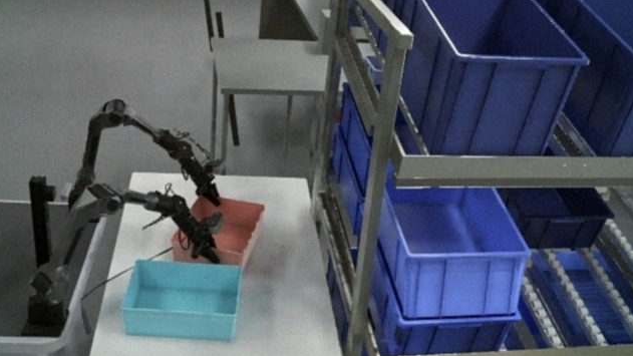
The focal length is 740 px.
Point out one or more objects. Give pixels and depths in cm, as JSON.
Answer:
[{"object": "light blue box", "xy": [169, 290], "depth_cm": 227.8}]

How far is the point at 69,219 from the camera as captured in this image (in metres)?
2.021

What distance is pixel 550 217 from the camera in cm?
242.2

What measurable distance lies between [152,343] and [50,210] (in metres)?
0.823

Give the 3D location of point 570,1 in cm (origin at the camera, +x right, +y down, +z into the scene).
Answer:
(71.3, -49.6, 209.5)

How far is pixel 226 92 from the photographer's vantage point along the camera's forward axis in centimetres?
337.6

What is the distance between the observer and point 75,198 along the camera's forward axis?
2567mm

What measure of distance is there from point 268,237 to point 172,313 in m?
0.625

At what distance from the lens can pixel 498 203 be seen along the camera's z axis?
2.152 meters

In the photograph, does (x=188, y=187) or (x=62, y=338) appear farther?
(x=188, y=187)

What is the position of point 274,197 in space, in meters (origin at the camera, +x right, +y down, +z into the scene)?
(-0.161, 0.073, 2.854)

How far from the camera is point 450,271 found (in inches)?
77.21

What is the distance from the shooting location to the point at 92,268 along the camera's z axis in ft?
11.604

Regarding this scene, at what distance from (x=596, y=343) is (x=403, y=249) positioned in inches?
29.45

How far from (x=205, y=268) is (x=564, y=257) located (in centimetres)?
169.3

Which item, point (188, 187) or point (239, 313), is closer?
point (239, 313)

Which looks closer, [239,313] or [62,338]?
[62,338]

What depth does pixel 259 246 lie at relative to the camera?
2545mm
